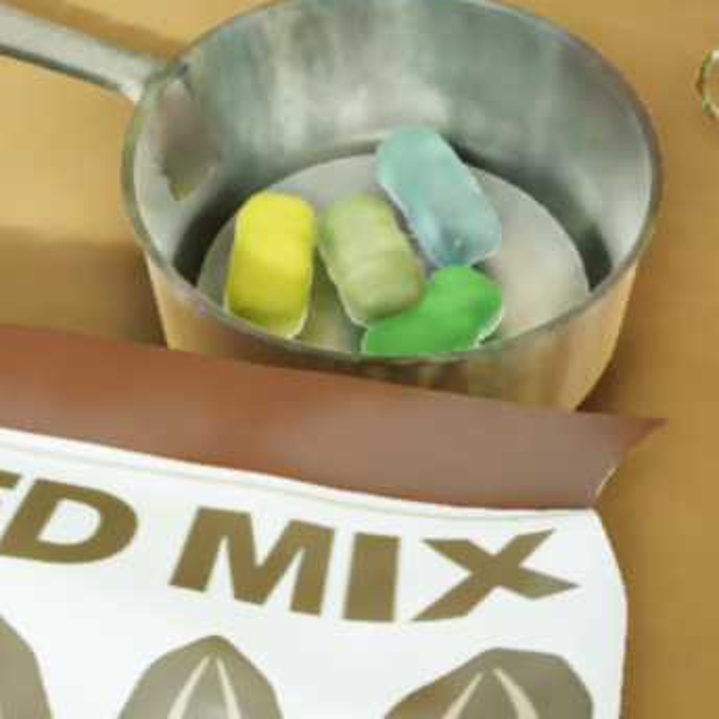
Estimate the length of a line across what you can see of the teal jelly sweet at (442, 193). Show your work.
Real size ≈ 1.1 cm
Opposite edges: (405, 217), (472, 174)
Size in the image = √((472 − 405)² + (217 − 174)²) = 80 px
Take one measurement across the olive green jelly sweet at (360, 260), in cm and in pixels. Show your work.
Real size ≈ 1.1 cm
Opposite edges: (330, 276), (407, 238)
Size in the image = √((407 − 330)² + (276 − 238)²) = 86 px
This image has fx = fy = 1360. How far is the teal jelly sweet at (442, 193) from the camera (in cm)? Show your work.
Distance = focal length × real size / size in the image = 1360 × 1.1 / 80 = 18.7 cm
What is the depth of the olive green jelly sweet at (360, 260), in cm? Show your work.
Distance = focal length × real size / size in the image = 1360 × 1.1 / 86 = 17.4 cm
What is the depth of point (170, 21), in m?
0.225
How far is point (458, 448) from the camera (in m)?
0.131
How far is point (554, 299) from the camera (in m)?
0.190
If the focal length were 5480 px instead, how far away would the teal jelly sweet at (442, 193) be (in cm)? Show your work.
Distance = focal length × real size / size in the image = 5480 × 1.1 / 80 = 75.4 cm
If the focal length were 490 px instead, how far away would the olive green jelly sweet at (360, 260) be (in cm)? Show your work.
Distance = focal length × real size / size in the image = 490 × 1.1 / 86 = 6.3 cm
